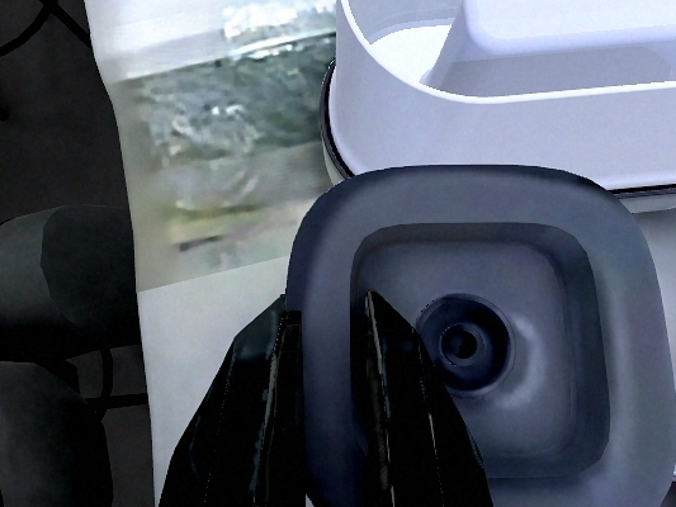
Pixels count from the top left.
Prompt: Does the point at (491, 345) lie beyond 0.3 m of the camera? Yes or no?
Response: No.

